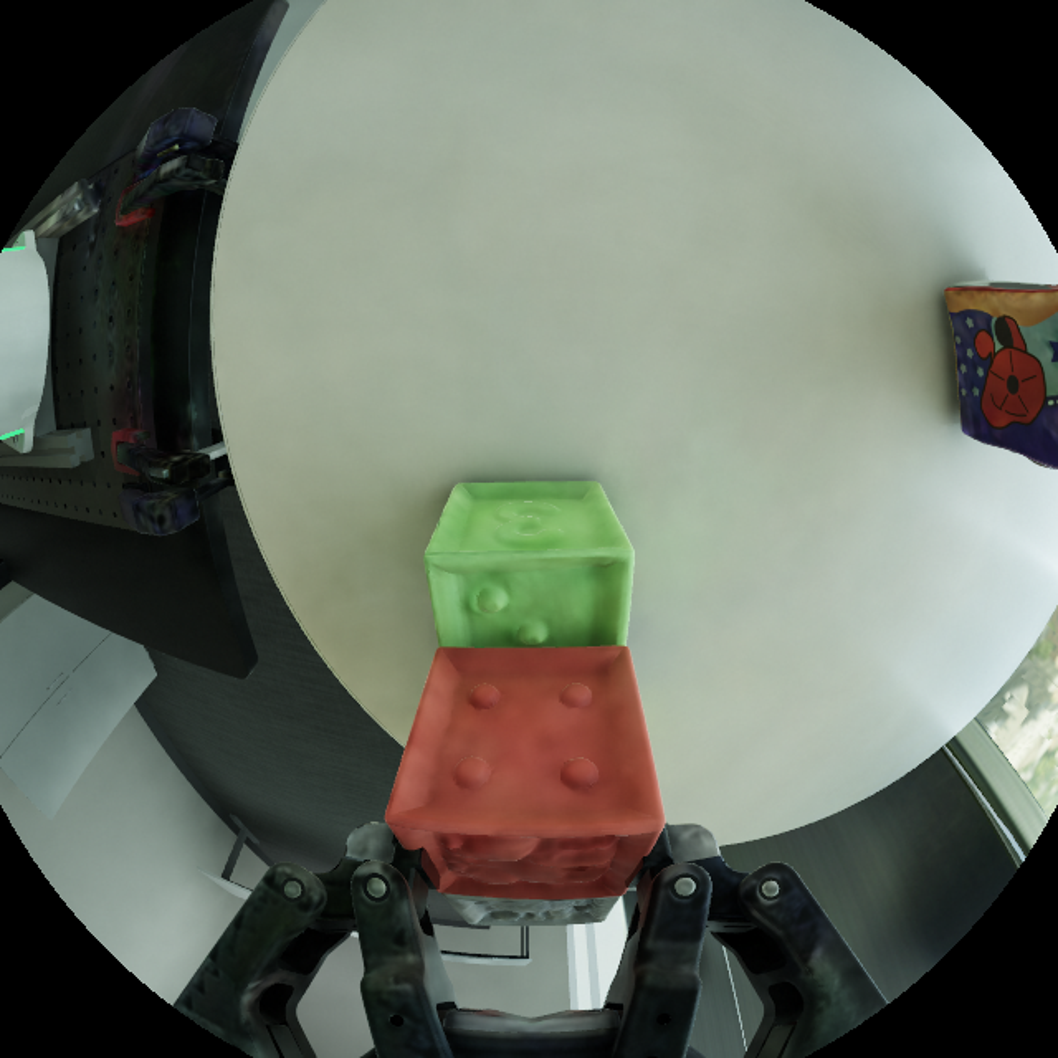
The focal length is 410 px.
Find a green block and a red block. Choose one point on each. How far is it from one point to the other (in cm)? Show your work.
Green block: at (518, 538), depth ~ 11.4 cm
Red block: at (571, 772), depth ~ 7.4 cm
Gap across the image ~ 4.9 cm
Depth gap = 11.4 - 7.4 = 4.0 cm
Distance = sqrt(gap across the image**2 + depth gap**2) = sqrt(4.9**2 + 4.0**2) = 6.3 cm
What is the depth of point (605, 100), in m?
0.088
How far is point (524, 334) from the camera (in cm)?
12.8
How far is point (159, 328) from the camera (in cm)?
17.2
